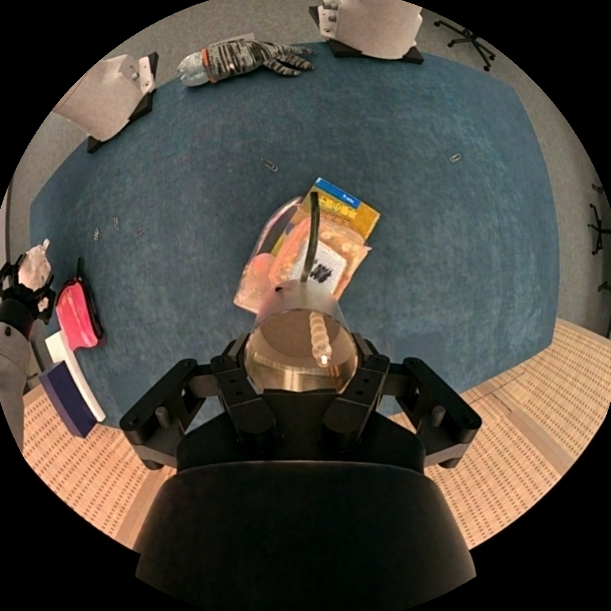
Between the white long box at (59,348) and the bottle at (199,79), the one more in the foreground is the bottle.
Looking through the camera, the spot at pixel (268,351) is about 7 inches away.
In this image, the depth of the spot at pixel (543,297) is roughly 12 inches.
Between the spot at pixel (287,384) and the spot at pixel (421,254), the one closer to the camera is the spot at pixel (287,384).
The photo places the spot at pixel (140,275) at a depth of 11 inches.
The z-distance from the camera to the spot at pixel (287,426) is 3 inches.
